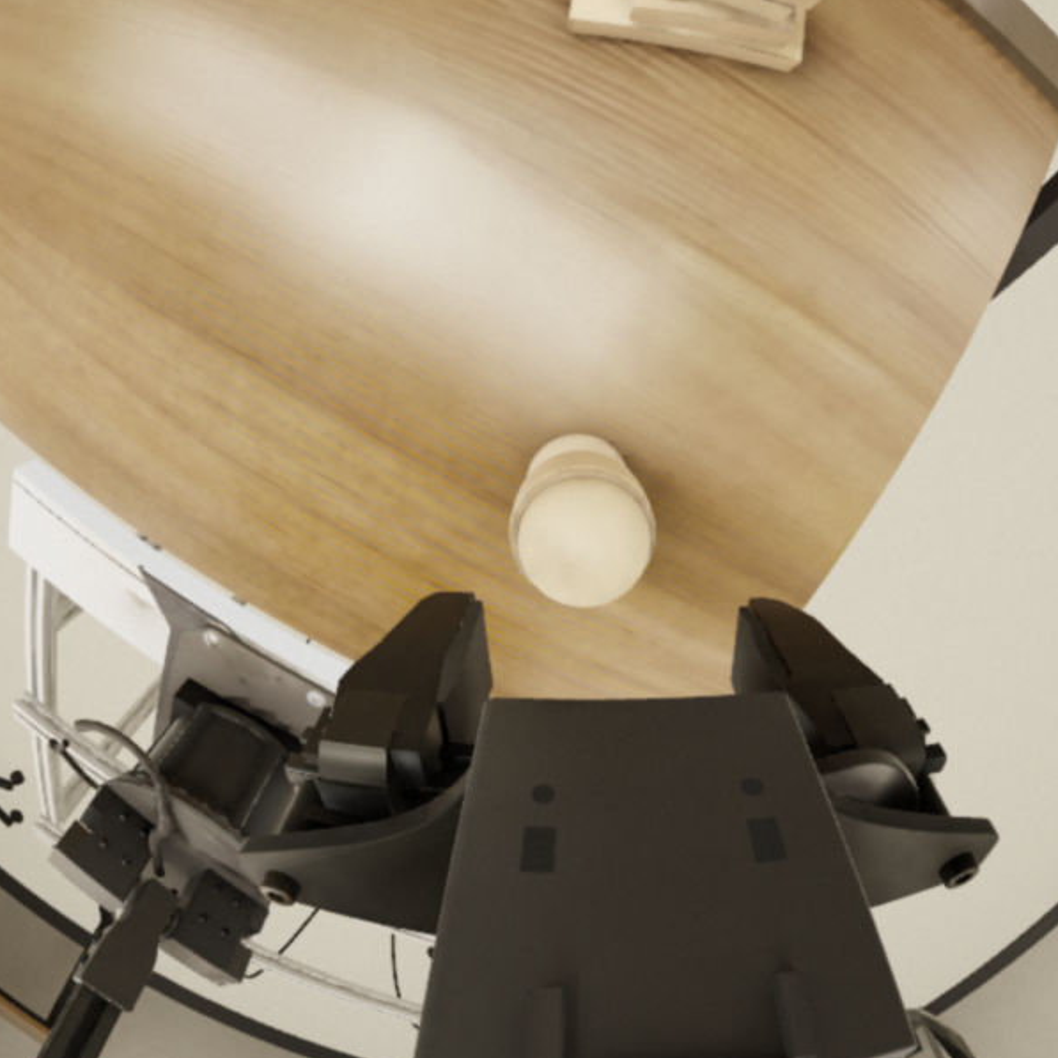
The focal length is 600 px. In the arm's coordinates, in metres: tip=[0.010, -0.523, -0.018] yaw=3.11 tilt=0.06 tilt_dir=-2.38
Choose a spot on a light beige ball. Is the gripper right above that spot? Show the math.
Light beige ball: pixel (598, 539)
Going straight down, the gripper lands at: (599, 540)
Offset right in the image ≈ -0.001 m
Offset up in the image ≈ 0.000 m
Image right, in the arm's axes = (cos(yaw), sin(yaw)) = (cos(3.11), sin(3.11)) = (-1.000, 0.032)
Image up, in the arm's axes = (-sin(yaw), cos(yaw)) = (-0.032, -1.000)
Move = offset right · image right + offset up · image up = -0.001 · (-1.000, 0.032) + 0.000 · (-0.032, -1.000) = (0.001, 0.000) m
Goal = tip + move = (0.010, -0.523) + (0.001, 0.000) = (0.011, -0.523) m
Length of the move = √(0.001² + 0.000²) = 0.001 m
Lined up (within 0.02 m)? 0.001 < 0.02, so yes
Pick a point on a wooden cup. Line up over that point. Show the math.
Wooden cup: pixel (592, 463)
Going straight down, the gripper lands at: (599, 540)
Offset right in the image ≈ 0.000 m
Offset up in the image ≈ 0.015 m
Image right, in the arm's axes = (cos(yaw), sin(yaw)) = (cos(3.11), sin(3.11)) = (-1.000, 0.032)
Image up, in the arm's axes = (-sin(yaw), cos(yaw)) = (-0.032, -1.000)
Move = offset right · image right + offset up · image up = 0.000 · (-1.000, 0.032) + 0.015 · (-0.032, -1.000) = (0.000, -0.015) m
Goal = tip + move = (0.010, -0.523) + (0.000, -0.015) = (0.010, -0.538) m
Length of the move = √(0.000² + (-0.015)²) = 0.015 m
Lined up already (within 0.02 m)? 0.015 < 0.02, so yes
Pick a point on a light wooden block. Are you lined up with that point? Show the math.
Light wooden block: pixel (591, 7)
Going straight down, the gripper lands at: (599, 540)
Offset right in the image ≈ 0.000 m
Offset up in the image ≈ 0.179 m
Image right, in the arm's axes = (cos(yaw), sin(yaw)) = (cos(3.11), sin(3.11)) = (-1.000, 0.032)
Image up, in the arm's axes = (-sin(yaw), cos(yaw)) = (-0.032, -1.000)
Move = offset right · image right + offset up · image up = 0.000 · (-1.000, 0.032) + 0.179 · (-0.032, -1.000) = (-0.006, -0.179) m
Goal = tip + move = (0.010, -0.523) + (-0.006, -0.179) = (0.004, -0.702) m
Length of the move = √((-0.006)² + (-0.179)²) = 0.179 m
Lined up (within 0.02 m)? 0.179 ≥ 0.02, so no
